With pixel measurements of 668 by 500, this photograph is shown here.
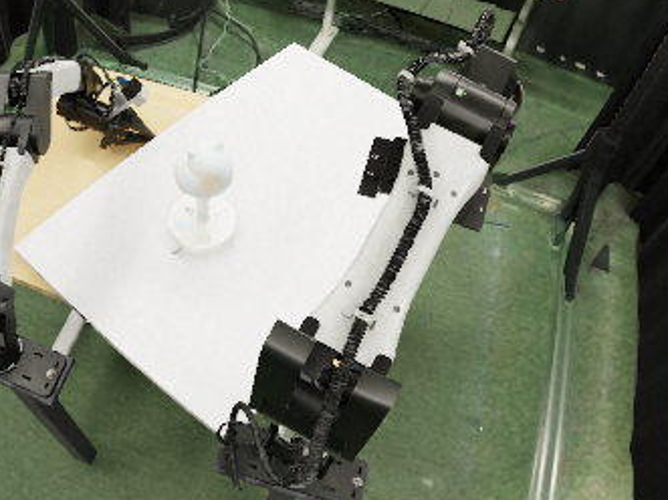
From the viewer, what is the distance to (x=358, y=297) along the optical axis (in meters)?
0.372

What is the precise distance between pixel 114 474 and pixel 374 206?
0.880m

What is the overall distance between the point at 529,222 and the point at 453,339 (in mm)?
583

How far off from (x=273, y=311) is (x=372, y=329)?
0.556 m

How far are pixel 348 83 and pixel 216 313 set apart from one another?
64.4cm

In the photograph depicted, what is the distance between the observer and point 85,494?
1.196 metres

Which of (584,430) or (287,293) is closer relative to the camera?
(287,293)

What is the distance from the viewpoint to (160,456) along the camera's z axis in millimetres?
1289

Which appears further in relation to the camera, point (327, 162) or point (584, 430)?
point (584, 430)

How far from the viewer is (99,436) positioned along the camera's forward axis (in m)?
1.285

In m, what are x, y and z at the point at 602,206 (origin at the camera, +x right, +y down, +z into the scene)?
(1.034, -0.162, 2.052)

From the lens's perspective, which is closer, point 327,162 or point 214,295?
point 214,295

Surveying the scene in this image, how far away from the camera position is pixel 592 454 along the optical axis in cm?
146.6

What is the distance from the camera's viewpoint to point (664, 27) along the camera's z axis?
5.035 feet

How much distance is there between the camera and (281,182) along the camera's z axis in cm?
106.2

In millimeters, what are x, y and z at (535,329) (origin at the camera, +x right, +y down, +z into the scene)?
(617, 247, 1681)

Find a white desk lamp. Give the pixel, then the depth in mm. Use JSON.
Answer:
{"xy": [194, 178], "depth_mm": 811}

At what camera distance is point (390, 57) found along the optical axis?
2.343 m
